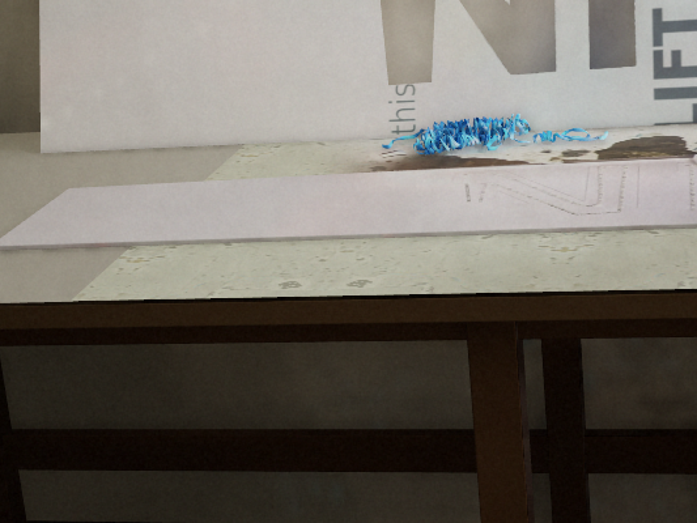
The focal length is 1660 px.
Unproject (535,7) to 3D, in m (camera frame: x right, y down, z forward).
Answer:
(0.301, -0.410, 2.687)

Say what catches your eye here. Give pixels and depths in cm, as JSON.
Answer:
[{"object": "white board", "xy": [294, 200], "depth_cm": 229.4}]

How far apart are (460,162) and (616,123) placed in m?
0.281

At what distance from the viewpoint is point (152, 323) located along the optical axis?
1959mm

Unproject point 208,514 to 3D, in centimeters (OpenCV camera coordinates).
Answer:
(-26.1, 47.2, 310.5)

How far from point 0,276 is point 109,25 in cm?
77.2

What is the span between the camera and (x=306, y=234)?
212.6cm

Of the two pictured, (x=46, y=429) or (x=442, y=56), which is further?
(x=46, y=429)

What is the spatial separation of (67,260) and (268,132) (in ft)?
2.051

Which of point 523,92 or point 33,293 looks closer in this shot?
point 33,293

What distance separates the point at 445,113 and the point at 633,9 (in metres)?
0.348

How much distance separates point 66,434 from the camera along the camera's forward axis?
3022 mm

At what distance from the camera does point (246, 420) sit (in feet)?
9.934

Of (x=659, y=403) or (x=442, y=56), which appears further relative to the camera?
(x=659, y=403)

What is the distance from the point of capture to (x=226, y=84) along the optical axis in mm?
2700

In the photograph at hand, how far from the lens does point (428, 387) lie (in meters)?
2.932

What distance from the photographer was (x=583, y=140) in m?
2.482

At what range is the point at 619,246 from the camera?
197.6 centimetres
